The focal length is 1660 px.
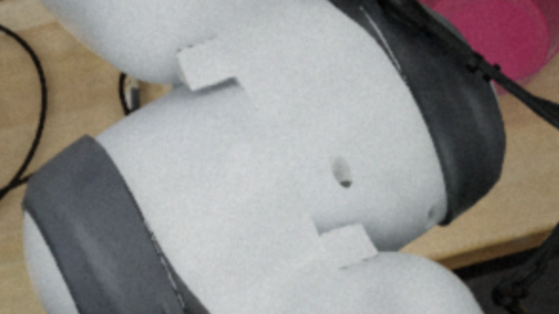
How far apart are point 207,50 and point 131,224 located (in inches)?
3.21

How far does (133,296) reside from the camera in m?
0.66

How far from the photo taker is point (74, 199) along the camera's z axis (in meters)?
0.67

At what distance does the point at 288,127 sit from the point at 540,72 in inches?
22.36

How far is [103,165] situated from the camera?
0.68 m

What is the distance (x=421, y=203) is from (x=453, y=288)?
5.4cm

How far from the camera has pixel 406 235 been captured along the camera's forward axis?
2.332 feet

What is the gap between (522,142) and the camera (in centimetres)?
119.0

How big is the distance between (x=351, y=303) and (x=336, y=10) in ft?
0.44

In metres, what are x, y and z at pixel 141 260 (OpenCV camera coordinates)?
(-0.055, 0.041, 0.661)

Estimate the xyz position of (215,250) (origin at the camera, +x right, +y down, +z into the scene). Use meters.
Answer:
(-0.026, 0.038, 0.665)

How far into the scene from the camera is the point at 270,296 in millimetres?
669

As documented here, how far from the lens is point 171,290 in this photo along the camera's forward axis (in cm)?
66.0

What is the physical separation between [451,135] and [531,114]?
20.42 inches

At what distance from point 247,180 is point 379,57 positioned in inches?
3.11

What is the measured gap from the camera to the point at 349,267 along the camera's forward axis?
0.67m

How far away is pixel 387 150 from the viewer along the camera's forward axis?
0.68m

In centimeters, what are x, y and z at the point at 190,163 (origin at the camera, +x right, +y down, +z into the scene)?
(-3.6, 0.3, 67.2)
